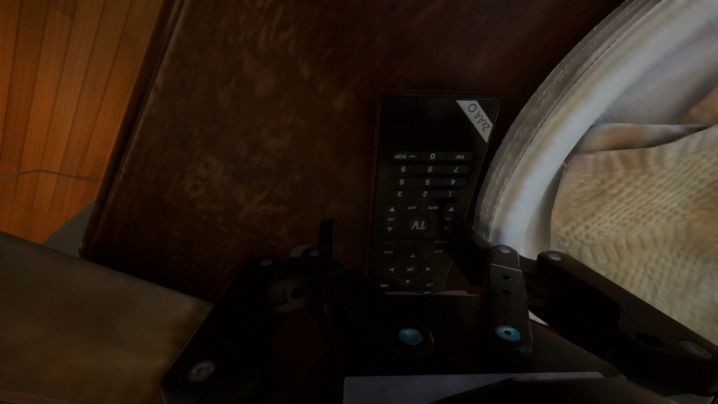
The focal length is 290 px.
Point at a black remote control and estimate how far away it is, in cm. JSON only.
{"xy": [412, 209], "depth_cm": 16.0}
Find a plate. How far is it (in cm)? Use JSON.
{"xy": [601, 47], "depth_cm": 11.0}
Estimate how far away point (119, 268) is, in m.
0.209
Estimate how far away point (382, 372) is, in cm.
6.9
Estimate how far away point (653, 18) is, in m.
0.103
